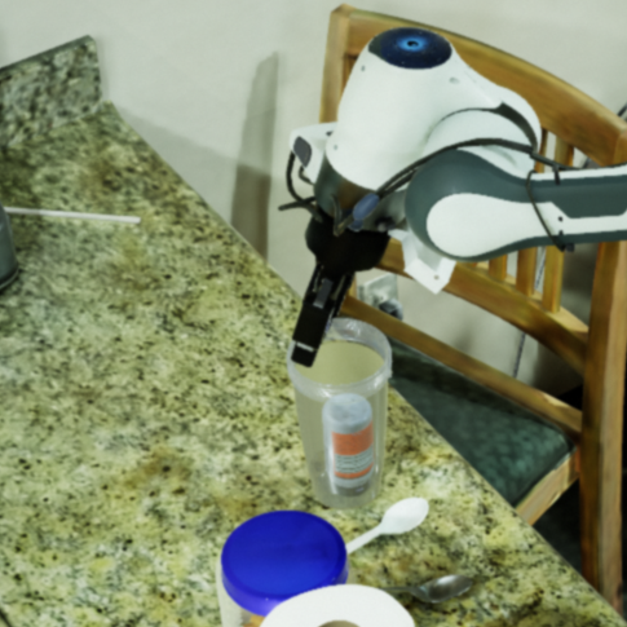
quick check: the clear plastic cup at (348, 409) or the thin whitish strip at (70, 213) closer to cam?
The clear plastic cup.
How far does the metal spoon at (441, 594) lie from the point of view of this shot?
Roughly 7.9 feet.
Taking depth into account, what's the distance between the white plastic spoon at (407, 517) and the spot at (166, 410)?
Looks like 1.0 feet.
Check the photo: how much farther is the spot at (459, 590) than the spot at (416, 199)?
1.0 feet behind.
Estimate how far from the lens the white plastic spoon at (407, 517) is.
I'd say 8.2 feet.
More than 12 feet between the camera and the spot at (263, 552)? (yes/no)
No
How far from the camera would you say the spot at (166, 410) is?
It's 8.7 feet away.
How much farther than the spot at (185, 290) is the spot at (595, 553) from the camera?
About 1.4 feet further away.
